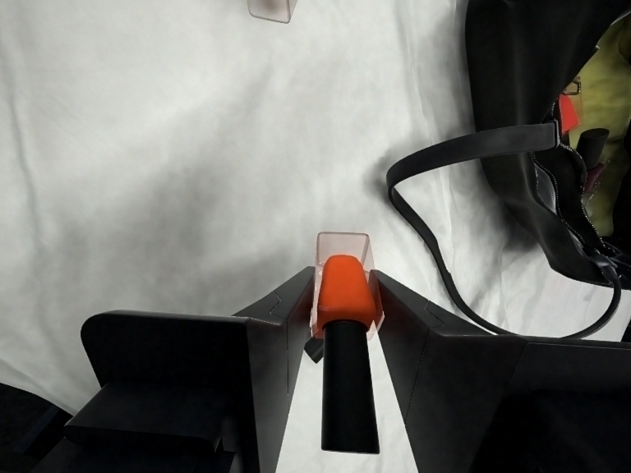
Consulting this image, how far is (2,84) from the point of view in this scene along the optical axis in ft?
0.317

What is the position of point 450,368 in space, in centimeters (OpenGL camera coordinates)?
(2.9, -2.9, -4.6)

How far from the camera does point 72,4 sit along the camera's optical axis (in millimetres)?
104

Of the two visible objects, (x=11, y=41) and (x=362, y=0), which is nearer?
(x=11, y=41)

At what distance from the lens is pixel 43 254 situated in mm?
106

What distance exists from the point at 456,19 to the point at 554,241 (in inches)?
9.01

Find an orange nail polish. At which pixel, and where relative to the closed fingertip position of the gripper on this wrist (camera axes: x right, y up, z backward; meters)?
(346, 283), offset (0.001, 0.002, 0.021)

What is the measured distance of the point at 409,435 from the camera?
0.208 ft

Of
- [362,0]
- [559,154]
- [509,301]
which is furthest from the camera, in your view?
[509,301]

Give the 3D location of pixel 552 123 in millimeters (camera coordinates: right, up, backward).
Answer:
(148, 70, -133)

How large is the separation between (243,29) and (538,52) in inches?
7.43

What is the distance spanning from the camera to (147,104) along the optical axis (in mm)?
121

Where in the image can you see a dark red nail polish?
(596, 175)

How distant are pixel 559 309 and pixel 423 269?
1.157 feet

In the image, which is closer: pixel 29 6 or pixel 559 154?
pixel 29 6

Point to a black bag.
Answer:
(516, 76)

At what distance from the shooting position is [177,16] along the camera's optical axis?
121 mm

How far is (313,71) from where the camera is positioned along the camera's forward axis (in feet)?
0.499

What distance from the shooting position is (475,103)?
21.5cm

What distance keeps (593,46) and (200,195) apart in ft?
0.794
